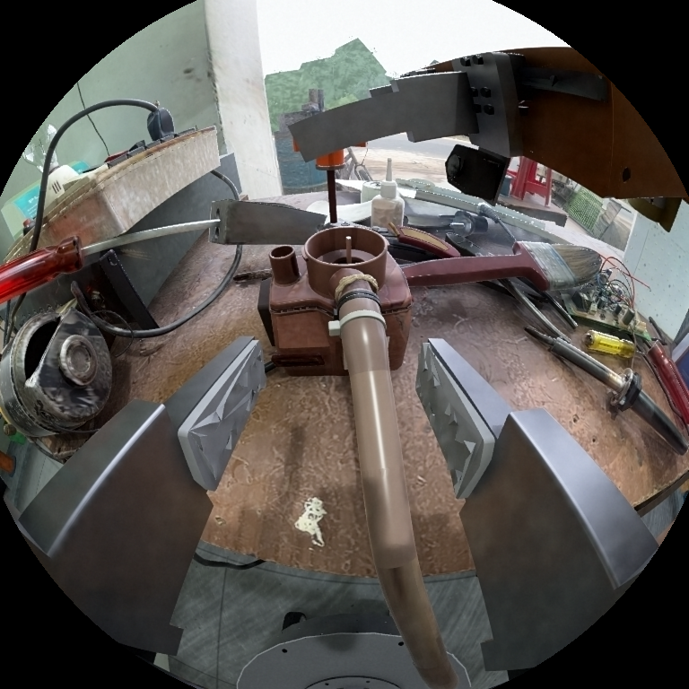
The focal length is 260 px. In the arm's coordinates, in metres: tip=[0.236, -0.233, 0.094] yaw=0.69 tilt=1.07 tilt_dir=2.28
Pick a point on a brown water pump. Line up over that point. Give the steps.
Brown water pump: at (284, 313)
Spot straight below the gripper: (347, 449)
Gap right in the image ≈ -0.034 m
Gap up in the image ≈ 0.058 m
Image right, in the arm's axes = (cos(yaw), sin(yaw)) = (cos(0.69), sin(0.69)) = (0.771, 0.637)
Image up, in the arm's axes = (-sin(yaw), cos(yaw)) = (-0.637, 0.771)
Move = gap right * image right + gap up * image up = -0.034 * (0.771, 0.637) + 0.058 * (-0.637, 0.771) = (-0.063, 0.023) m
New position = tip + move = (0.236, -0.233) + (-0.063, 0.023) = (0.173, -0.210) m
Distance to move = sqrt((-0.063)^2 + 0.023^2) = 0.067 m
Already lined up (within 0.02 m)? 0.067 >= 0.02, so no
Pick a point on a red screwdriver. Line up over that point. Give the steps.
Red screwdriver: at (70, 248)
Spot straight below the gripper: (347, 449)
Gap right in the image ≈ -0.186 m
Gap up in the image ≈ 0.068 m
Image right, in the arm's axes = (cos(yaw), sin(yaw)) = (cos(0.69), sin(0.69)) = (0.771, 0.637)
Image up, in the arm's axes = (-sin(yaw), cos(yaw)) = (-0.637, 0.771)
Move = gap right * image right + gap up * image up = -0.186 * (0.771, 0.637) + 0.068 * (-0.637, 0.771) = (-0.187, -0.066) m
New position = tip + move = (0.236, -0.233) + (-0.187, -0.066) = (0.049, -0.299) m
Distance to move = sqrt((-0.187)^2 + (-0.066)^2) = 0.198 m
Already lined up (within 0.02 m)? 0.198 >= 0.02, so no
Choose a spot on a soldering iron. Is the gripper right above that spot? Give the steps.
Soldering iron: at (628, 389)
Spot straight below the gripper: (347, 449)
Gap right in the image ≈ 0.218 m
Gap up in the image ≈ 0.005 m
Image right, in the arm's axes = (cos(yaw), sin(yaw)) = (cos(0.69), sin(0.69)) = (0.771, 0.637)
Image up, in the arm's axes = (-sin(yaw), cos(yaw)) = (-0.637, 0.771)
Move = gap right * image right + gap up * image up = 0.218 * (0.771, 0.637) + 0.005 * (-0.637, 0.771) = (0.165, 0.143) m
New position = tip + move = (0.236, -0.233) + (0.165, 0.143) = (0.401, -0.090) m
Distance to move = sqrt(0.165^2 + 0.143^2) = 0.218 m
Lined up (within 0.02 m)? 0.218 >= 0.02, so no
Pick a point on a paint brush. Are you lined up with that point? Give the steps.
Paint brush: at (565, 270)
Spot straight below the gripper: (347, 449)
Gap right in the image ≈ 0.210 m
Gap up in the image ≈ 0.130 m
Image right, in the arm's axes = (cos(yaw), sin(yaw)) = (cos(0.69), sin(0.69)) = (0.771, 0.637)
Image up, in the arm's axes = (-sin(yaw), cos(yaw)) = (-0.637, 0.771)
Move = gap right * image right + gap up * image up = 0.210 * (0.771, 0.637) + 0.130 * (-0.637, 0.771) = (0.079, 0.234) m
New position = tip + move = (0.236, -0.233) + (0.079, 0.234) = (0.315, 0.001) m
Distance to move = sqrt(0.079^2 + 0.234^2) = 0.247 m
Lined up (within 0.02 m)? 0.247 >= 0.02, so no
